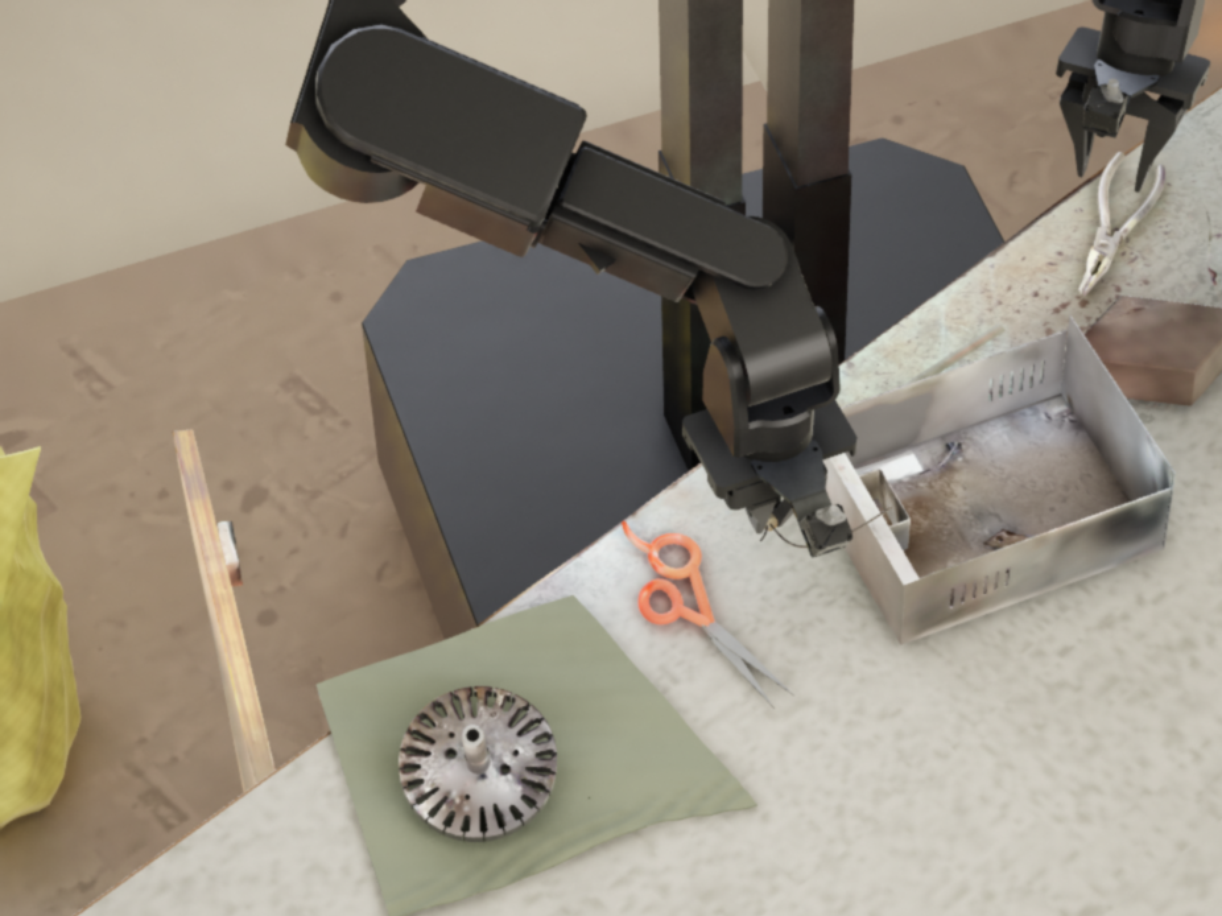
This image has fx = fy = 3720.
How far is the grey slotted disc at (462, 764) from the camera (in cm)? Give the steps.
Physical size ≈ 10.7 cm
Opposite edges: (398, 764), (556, 764)
Size in pixels = 556 − 398 = 158 px
Depth = focal length × physical size / size in pixels = 3720 × 10.7 / 158 = 251.9 cm
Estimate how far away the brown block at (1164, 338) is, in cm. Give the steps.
Physical size ≈ 7.7 cm
Opposite edges: (1156, 402), (1169, 301)
Size in pixels = √((1169 − 1156)² + (402 − 301)²) = 102 px
Depth = focal length × physical size / size in pixels = 3720 × 7.7 / 102 = 280.8 cm
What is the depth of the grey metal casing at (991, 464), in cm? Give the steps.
Physical size ≈ 17.9 cm
Opposite edges: (952, 368), (1043, 593)
Size in pixels = √((1043 − 952)² + (593 − 368)²) = 243 px
Depth = focal length × physical size / size in pixels = 3720 × 17.9 / 243 = 274.0 cm
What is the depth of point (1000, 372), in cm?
269.2
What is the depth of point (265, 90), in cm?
401.8
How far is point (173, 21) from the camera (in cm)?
408.5
